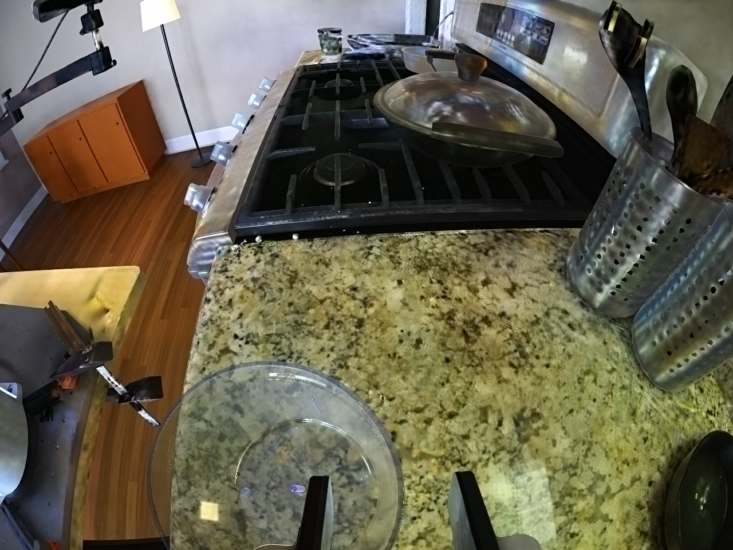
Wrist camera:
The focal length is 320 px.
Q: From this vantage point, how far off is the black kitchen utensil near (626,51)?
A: I'd say 17.8cm.
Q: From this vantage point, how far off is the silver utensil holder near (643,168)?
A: I'd say 18.6cm.
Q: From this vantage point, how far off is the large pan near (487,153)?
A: I'd say 33.8cm.
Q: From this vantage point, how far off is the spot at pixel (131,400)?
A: I'd say 32.6cm.
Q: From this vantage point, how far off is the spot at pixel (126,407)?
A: I'd say 105.2cm.
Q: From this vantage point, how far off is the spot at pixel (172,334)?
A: I'd say 129.4cm.
